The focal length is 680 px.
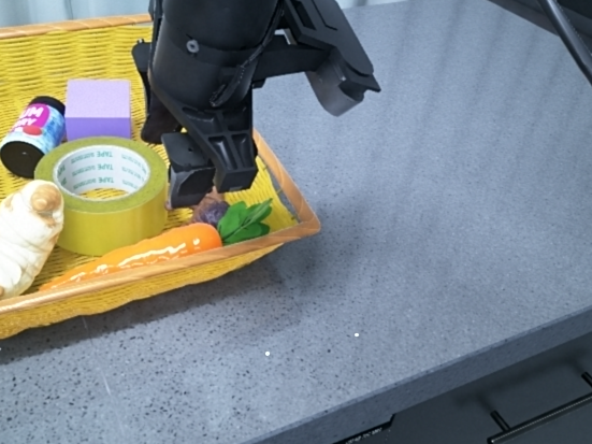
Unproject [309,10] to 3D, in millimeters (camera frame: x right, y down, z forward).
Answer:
(8, -122, 393)

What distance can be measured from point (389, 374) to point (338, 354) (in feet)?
0.13

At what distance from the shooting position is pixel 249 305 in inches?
21.06

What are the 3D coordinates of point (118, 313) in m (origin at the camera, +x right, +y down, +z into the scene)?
(-0.135, 0.069, 0.512)

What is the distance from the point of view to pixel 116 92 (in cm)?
62.9

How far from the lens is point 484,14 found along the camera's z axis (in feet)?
3.47

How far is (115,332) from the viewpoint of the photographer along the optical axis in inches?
19.58

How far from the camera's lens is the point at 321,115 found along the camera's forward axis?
0.77 m

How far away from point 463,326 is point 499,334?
0.03 metres

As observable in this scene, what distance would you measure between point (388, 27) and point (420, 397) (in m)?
0.61

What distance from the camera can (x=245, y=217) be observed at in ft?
1.79

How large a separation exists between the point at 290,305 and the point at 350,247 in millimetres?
93

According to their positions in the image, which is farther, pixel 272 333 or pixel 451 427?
pixel 451 427

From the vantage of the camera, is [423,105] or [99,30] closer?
[99,30]

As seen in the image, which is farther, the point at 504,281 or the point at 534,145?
the point at 534,145

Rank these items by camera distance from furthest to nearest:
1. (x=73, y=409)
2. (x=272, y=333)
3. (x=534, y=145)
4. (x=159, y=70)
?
1. (x=534, y=145)
2. (x=272, y=333)
3. (x=73, y=409)
4. (x=159, y=70)

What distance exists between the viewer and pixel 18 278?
48.4cm

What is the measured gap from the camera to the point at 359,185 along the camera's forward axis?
2.218ft

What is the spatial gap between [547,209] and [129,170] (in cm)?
40.6

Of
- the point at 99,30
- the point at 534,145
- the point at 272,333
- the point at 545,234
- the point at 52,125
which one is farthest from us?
the point at 534,145

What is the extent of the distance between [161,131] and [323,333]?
0.20m

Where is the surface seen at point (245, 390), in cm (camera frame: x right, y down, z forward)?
(-3.5, 11.7, 47.4)

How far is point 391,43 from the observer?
939mm
